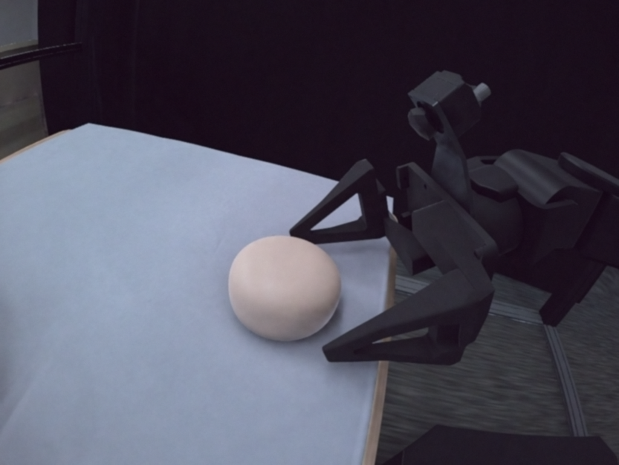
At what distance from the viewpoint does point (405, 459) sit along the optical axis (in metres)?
0.40

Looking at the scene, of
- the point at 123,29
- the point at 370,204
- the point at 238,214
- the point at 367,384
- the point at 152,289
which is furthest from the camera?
the point at 123,29

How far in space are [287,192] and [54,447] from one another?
298 millimetres

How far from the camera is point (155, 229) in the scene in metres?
0.24

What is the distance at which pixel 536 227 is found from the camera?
164 mm

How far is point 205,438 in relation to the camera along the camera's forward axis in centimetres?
12.1

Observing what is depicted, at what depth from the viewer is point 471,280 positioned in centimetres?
12.9

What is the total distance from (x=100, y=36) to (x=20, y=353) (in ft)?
4.07

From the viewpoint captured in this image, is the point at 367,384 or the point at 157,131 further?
the point at 157,131

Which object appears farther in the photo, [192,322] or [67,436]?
[192,322]

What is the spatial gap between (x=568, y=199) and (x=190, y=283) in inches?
10.72

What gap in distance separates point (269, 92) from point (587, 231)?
3.778 feet

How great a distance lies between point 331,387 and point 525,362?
1119 millimetres

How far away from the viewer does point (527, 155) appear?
0.642ft

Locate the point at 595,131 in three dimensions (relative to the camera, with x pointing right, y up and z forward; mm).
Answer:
(1130, 397, 833)

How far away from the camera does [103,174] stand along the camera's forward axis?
29.6 centimetres

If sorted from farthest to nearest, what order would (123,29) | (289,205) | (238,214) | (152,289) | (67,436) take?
(123,29), (289,205), (238,214), (152,289), (67,436)

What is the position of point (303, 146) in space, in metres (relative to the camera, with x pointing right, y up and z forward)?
(-0.023, 0.342, 1.228)

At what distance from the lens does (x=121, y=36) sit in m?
1.02

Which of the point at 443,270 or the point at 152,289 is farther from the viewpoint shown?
the point at 152,289

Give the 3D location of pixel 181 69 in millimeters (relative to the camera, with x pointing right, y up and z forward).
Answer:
(-513, 649, 1072)

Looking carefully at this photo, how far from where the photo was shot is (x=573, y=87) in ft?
2.66
